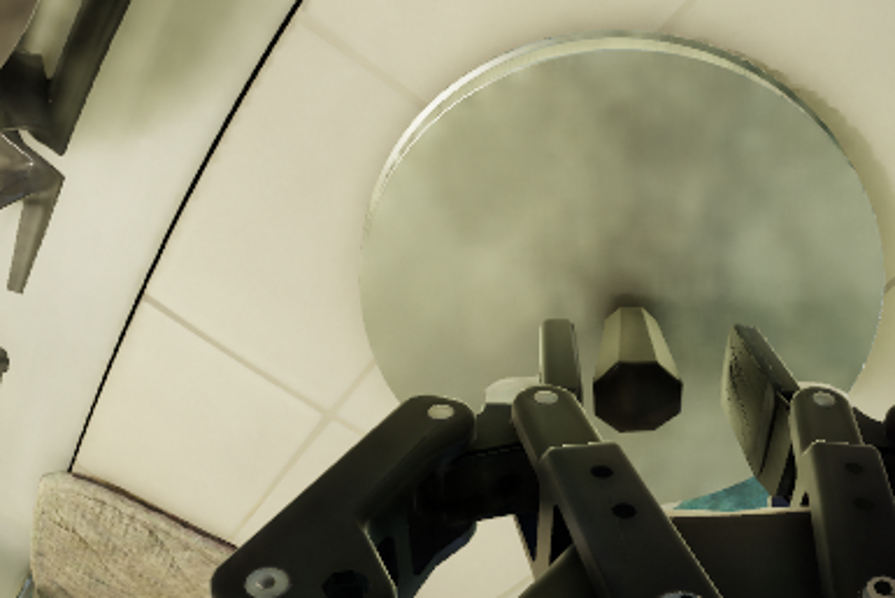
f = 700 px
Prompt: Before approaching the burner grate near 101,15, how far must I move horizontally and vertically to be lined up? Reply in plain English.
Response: Correction is 15.4 cm to the left and 9.1 cm up.

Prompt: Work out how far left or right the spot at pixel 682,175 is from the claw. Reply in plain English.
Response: 0.9 cm to the right, roughly.

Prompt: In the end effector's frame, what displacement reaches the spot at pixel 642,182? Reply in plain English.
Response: It's 0.0 cm to the left, 4.0 cm up and 1.6 cm forward.

